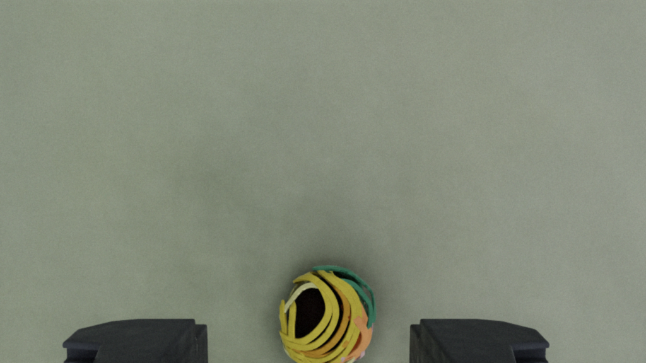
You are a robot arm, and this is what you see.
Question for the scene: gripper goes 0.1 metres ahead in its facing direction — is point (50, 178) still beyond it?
nope
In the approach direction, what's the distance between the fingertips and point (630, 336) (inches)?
approximately 1.2 inches
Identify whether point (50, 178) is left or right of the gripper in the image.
left
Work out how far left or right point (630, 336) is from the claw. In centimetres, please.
11.6 centimetres to the right
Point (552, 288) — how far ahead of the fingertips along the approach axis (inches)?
approximately 1.4 inches
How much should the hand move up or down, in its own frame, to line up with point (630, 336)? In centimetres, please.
1.1 centimetres down
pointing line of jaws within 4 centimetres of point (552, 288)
nope
